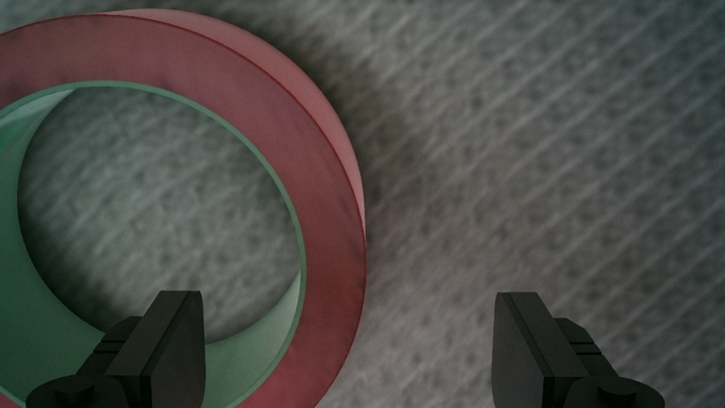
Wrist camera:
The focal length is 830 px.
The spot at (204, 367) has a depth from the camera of 15.4 cm.
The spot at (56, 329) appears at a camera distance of 21.4 cm.
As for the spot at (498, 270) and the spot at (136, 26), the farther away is the spot at (498, 270).
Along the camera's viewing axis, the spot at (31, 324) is 20.7 cm out.
